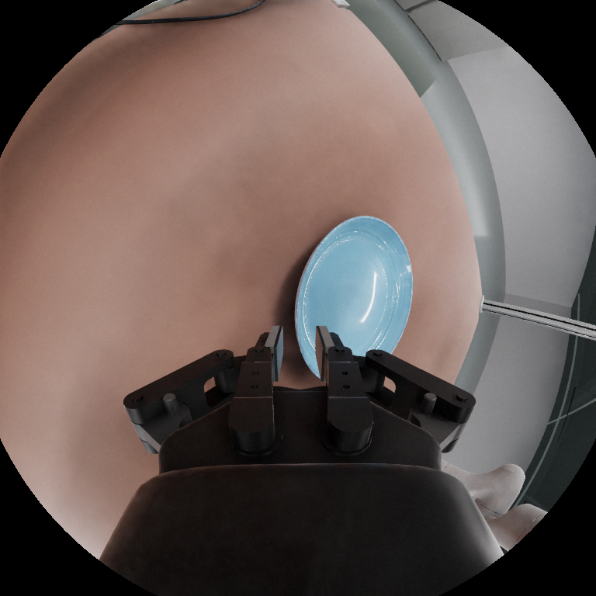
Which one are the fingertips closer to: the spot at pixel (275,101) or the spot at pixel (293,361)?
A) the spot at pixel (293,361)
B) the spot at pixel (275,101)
A
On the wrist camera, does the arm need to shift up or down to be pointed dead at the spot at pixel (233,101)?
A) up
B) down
A
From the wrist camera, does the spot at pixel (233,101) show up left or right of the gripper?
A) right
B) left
B
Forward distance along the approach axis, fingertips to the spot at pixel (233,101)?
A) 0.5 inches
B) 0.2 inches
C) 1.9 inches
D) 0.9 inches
C
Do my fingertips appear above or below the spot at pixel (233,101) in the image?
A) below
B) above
A
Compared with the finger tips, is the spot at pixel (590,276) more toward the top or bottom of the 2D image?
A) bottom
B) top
B
